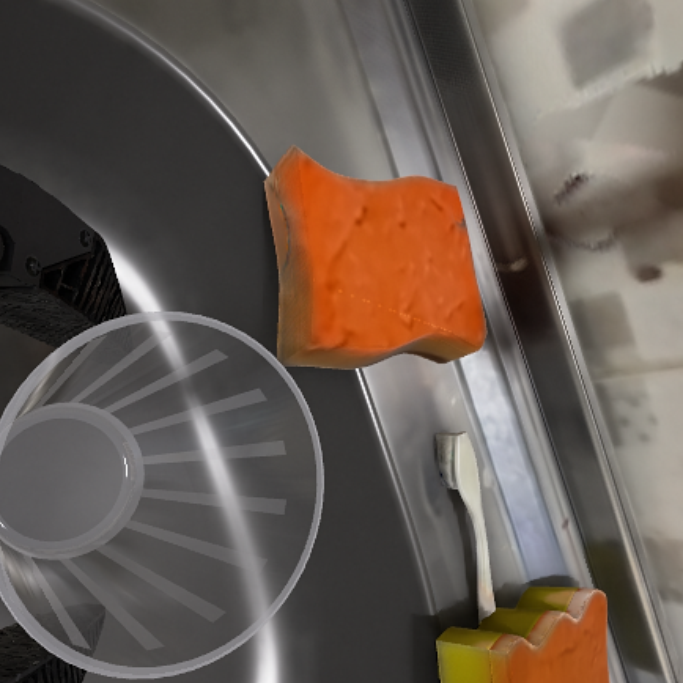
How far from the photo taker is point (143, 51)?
0.609 ft

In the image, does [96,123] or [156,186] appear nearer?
[96,123]

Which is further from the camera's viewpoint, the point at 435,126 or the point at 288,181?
the point at 435,126

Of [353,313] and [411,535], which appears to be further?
[411,535]

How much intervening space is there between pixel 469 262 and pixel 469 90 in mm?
87

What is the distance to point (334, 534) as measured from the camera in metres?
0.255

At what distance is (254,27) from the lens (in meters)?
0.218

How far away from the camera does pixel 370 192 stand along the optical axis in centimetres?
20.4

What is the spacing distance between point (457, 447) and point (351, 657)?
12.2 centimetres

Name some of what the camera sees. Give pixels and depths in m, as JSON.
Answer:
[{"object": "orange sponge", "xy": [362, 293], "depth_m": 0.195}, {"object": "ribbed glass", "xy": [145, 490], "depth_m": 0.235}, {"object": "white toothbrush", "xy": [455, 460], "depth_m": 0.224}]

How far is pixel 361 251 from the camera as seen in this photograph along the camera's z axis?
0.648 ft

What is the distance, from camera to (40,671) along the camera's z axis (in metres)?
0.120

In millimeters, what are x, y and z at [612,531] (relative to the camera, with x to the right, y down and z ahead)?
(136, 95, 268)

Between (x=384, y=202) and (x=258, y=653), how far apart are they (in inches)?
9.31

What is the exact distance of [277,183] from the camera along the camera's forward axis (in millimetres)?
195

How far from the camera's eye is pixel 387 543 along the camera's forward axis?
23.0cm

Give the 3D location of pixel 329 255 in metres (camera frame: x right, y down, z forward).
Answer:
(-0.004, -0.030, 0.188)

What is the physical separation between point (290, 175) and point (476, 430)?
151 mm
